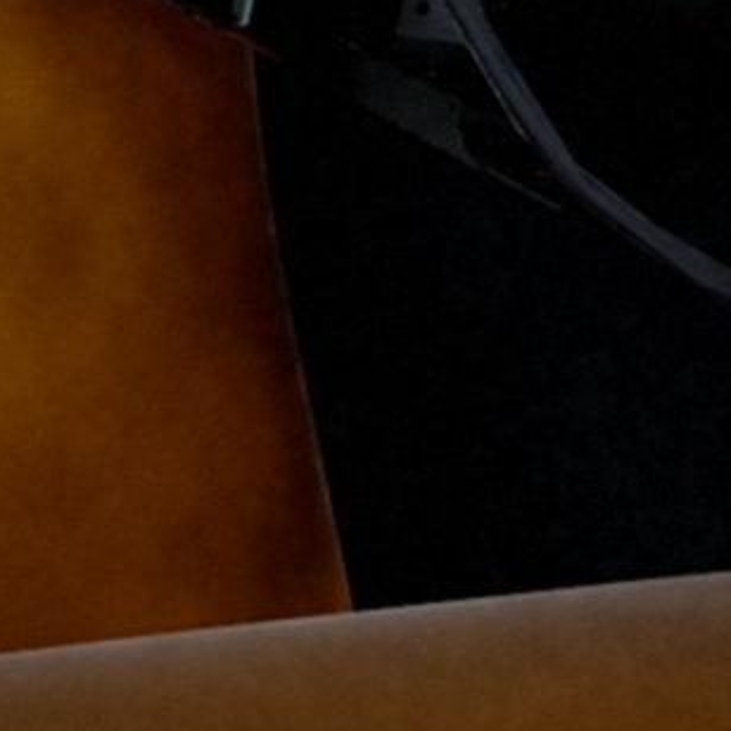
Is pixel (618,352) nearer the camera than pixel (494,694), or is it the reverse?
pixel (494,694)

pixel (613,554) further than 80 inches from cam
no

So how far away from us is pixel (46,86) in this picture? Roughly is fine.
~32 inches

